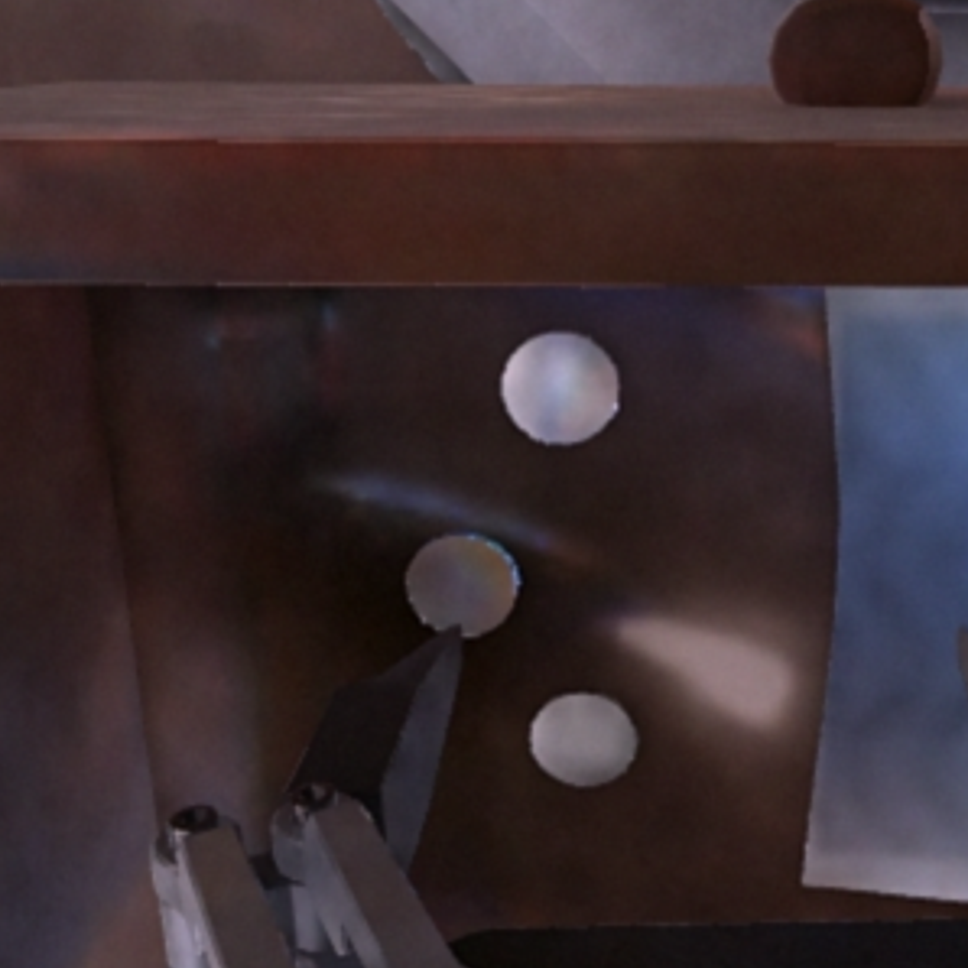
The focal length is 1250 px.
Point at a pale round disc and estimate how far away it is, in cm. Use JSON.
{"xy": [553, 407], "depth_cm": 26.6}
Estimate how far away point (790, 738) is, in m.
0.292
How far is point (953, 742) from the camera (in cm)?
28.3
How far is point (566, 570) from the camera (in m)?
0.280
